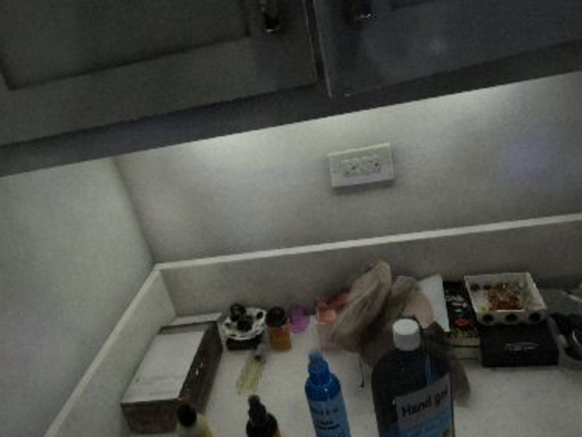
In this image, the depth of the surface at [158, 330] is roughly 0.945 metres.
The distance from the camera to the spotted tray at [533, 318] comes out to 0.801 metres.
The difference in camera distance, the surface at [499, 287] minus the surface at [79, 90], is 0.372 metres.
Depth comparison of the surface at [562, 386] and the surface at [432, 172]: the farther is the surface at [432, 172].
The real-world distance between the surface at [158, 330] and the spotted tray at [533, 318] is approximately 0.679 metres.
